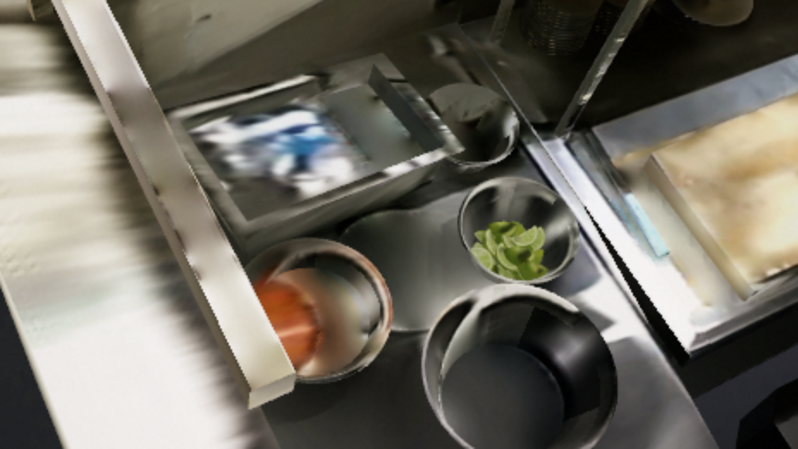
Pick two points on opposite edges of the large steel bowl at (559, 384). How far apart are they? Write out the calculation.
Physical span ~ 28.5 cm
Opposite edges: (423, 376), (617, 376)
Span in pixels = 617 - 423 = 194 px
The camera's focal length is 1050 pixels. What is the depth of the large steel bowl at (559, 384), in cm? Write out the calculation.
Depth = focal length * physical span / span in pixels = 1050 * 28.5 / 194 = 154.3 cm
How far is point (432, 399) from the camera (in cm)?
146.2
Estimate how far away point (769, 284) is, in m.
1.732
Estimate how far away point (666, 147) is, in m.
1.852
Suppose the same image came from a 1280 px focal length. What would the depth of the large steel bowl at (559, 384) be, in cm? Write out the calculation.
Depth = focal length * physical span / span in pixels = 1280 * 28.5 / 194 = 188.0 cm
